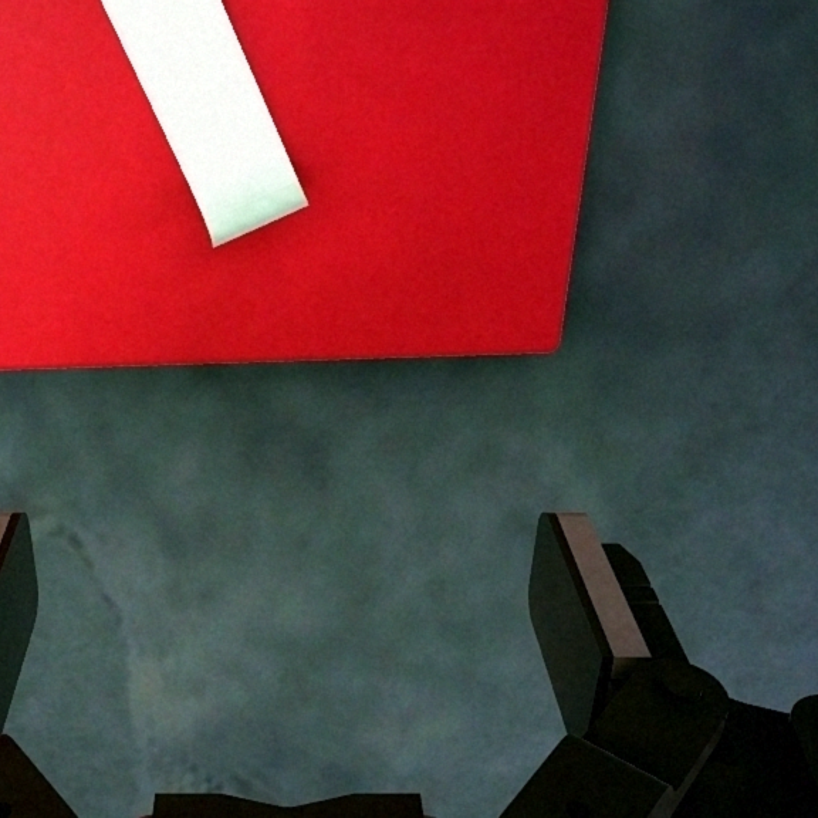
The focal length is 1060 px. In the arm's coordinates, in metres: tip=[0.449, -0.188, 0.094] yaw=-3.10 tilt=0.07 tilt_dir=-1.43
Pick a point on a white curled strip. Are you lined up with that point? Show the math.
White curled strip: pixel (202, 124)
Where the gripper would land: (283, 412)
Error right in the image ≈ -0.014 m
Error up in the image ≈ 0.065 m
Image right, in the arm's axes = (cos(yaw), sin(yaw)) = (cos(-3.10), sin(-3.10)) = (-0.999, -0.042)
Image up, in the arm's axes = (-sin(yaw), cos(yaw)) = (0.042, -0.999)
Move = error right * image right + error up * image up = -0.014 * (-0.999, -0.042) + 0.065 * (0.042, -0.999) = (0.017, -0.064) m
New position = tip + move = (0.449, -0.188) + (0.017, -0.064) = (0.466, -0.252) m
Distance to move = sqrt(0.017^2 + (-0.064)^2) = 0.066 m
Lined up (within 0.02 m)? 0.066 >= 0.02, so no
